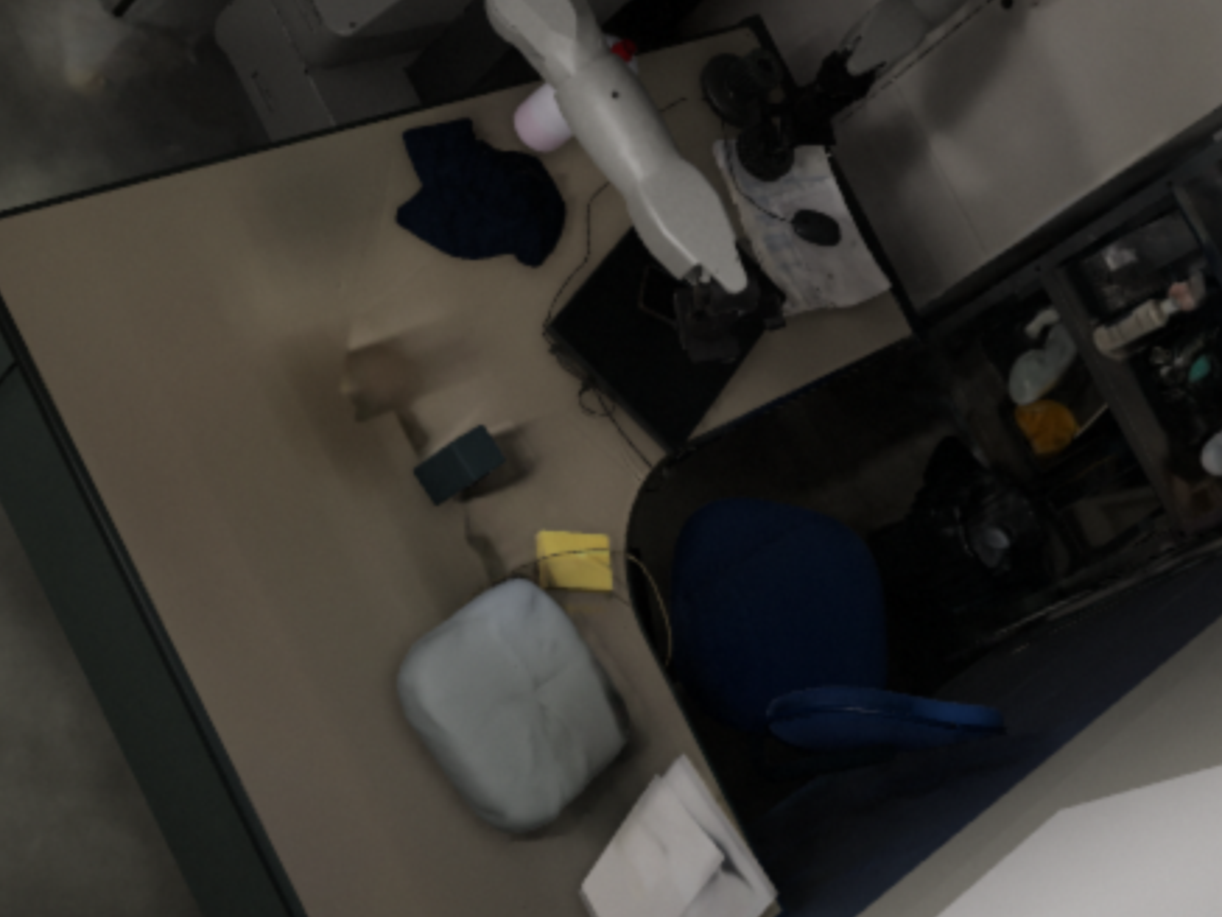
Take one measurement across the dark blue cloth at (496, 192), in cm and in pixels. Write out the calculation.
True span: about 19.9 cm
Edge pixels: (422, 183), (561, 200)
Span in the image = sqrt((561 - 422)^2 + (200 - 183)^2) = 140 px
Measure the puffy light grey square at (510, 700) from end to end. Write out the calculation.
True span: about 26.4 cm
Edge pixels: (451, 618), (577, 793)
Span in the image = sqrt((577 - 451)^2 + (793 - 618)^2) = 216 px
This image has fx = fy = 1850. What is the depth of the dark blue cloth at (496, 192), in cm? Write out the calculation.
Distance = focal length * true span / span in the image = 1850 * 19.9 / 140 = 263.0 cm
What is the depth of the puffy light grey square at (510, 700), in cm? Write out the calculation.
Distance = focal length * true span / span in the image = 1850 * 26.4 / 216 = 226.1 cm
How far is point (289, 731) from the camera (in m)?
2.131
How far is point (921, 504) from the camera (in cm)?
369.8
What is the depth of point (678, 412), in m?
2.649
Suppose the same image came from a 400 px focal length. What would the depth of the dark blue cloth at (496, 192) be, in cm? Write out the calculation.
Distance = focal length * true span / span in the image = 400 * 19.9 / 140 = 56.9 cm
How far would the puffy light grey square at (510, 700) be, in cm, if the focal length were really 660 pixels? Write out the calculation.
Distance = focal length * true span / span in the image = 660 * 26.4 / 216 = 80.7 cm
